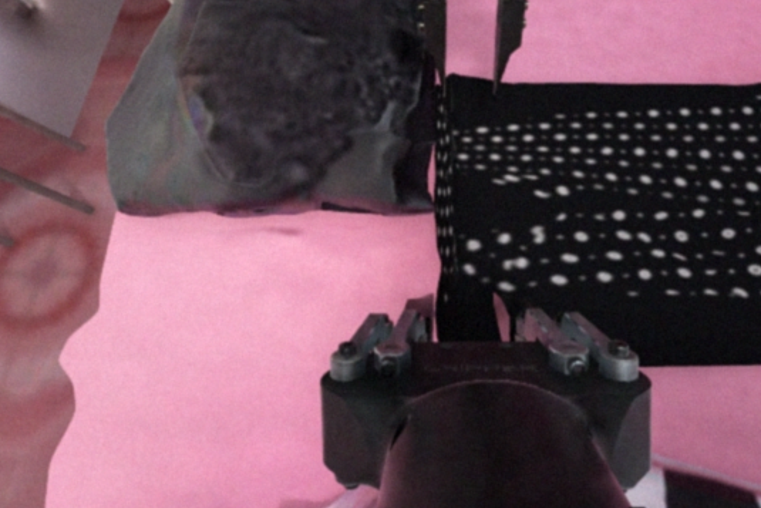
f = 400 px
Q1. If we only count the gripper's forward direction, how far is the folded dark garment at (353, 167) from the fingertips (cm)?
A1. About 4.3 centimeters

Q2. Moving forward 20 centimeters along where it's aimed, does the hand stay short of the point at (630, 108)? Write 1 for yes and 0 for no.
A2. 0

Q3. gripper to the folded dark garment at (353, 167): go left or go right?
A3. Left

Q4. What is the distance that the fingertips are from the point at (404, 162) (cm)?
A4. About 11.7 centimeters

Q5. Seen from my wrist camera, is the folded dark garment at (353, 167) above or below my line, and how far (cm)?
A5. Up 7.6 centimeters

Q6. how far is the point at (630, 108) off the gripper centerline, left or right (cm)?
A6. Right 13.6 centimeters

